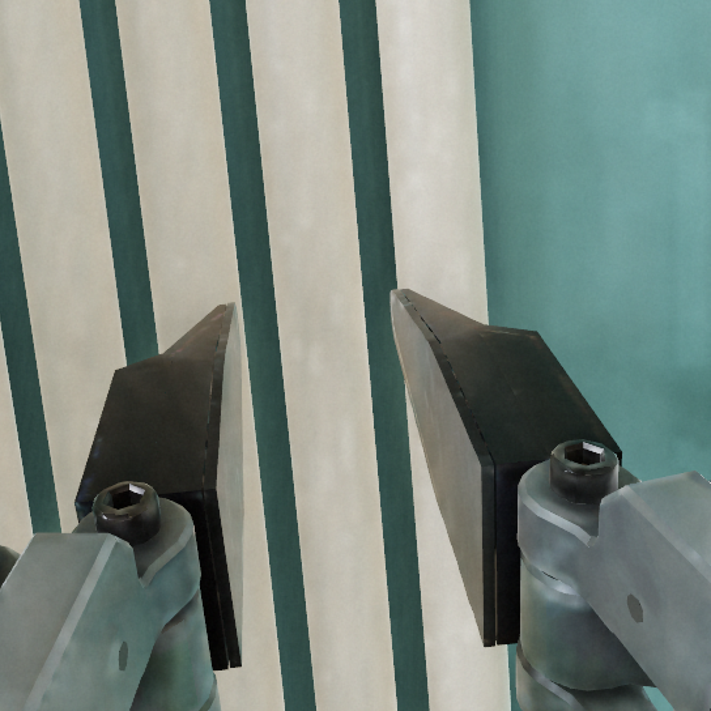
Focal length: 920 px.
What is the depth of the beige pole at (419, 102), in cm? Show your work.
Physical span ≈ 1.5 cm
Opposite edges: (384, 105), (475, 98)
Span in the image = √((475 - 384)² + (105 - 98)²) = 91 px
Distance = focal length · physical span / span in the image = 920 · 1.5 / 91 = 15.2 cm
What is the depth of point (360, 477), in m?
0.164
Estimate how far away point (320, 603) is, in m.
0.169
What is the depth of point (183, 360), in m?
0.105
